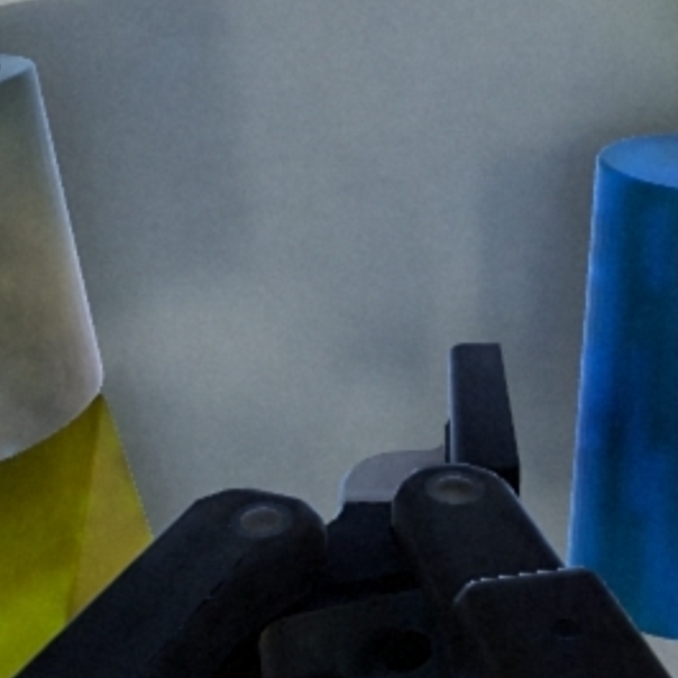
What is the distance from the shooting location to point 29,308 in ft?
0.499

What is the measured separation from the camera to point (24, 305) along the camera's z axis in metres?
0.151

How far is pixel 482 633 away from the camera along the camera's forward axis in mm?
98

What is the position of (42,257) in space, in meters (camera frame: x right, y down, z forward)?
(-0.035, -0.010, 0.153)

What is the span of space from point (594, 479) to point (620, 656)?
0.236ft

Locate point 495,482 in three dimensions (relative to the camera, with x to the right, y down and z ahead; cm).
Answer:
(1.5, 1.4, 12.6)

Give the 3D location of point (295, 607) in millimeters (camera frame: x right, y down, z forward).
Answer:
(-4, 24, 119)

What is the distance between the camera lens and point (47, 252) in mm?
155

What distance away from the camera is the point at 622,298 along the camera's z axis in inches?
5.98

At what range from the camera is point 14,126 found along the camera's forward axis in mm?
148

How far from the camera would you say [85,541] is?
0.174 m

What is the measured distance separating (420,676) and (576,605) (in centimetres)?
3.1

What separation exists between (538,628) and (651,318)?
0.203 ft

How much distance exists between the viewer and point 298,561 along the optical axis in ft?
0.383

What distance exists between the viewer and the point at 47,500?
0.178 metres
